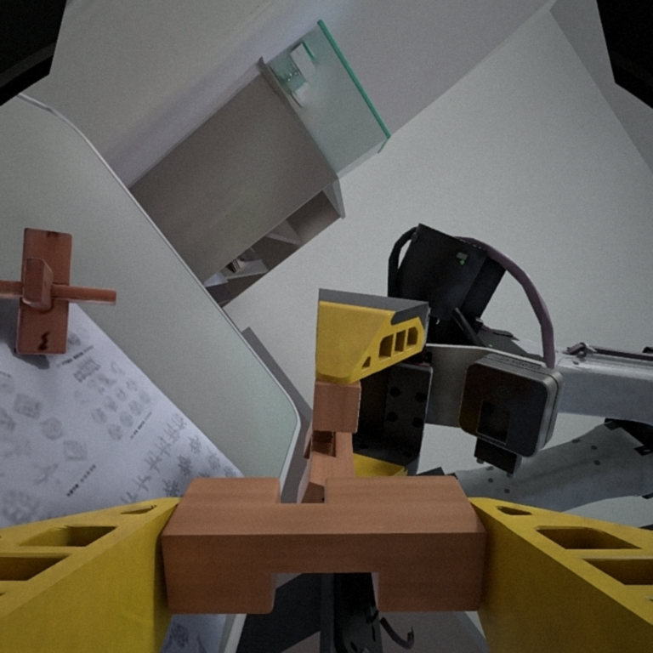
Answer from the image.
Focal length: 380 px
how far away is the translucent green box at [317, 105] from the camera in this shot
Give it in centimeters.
91.8
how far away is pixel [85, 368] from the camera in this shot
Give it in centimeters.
30.6
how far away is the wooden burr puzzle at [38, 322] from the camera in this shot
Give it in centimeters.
26.5
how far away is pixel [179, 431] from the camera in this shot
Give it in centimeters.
35.7
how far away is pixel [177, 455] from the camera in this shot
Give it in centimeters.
33.5
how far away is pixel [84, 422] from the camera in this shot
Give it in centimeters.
27.5
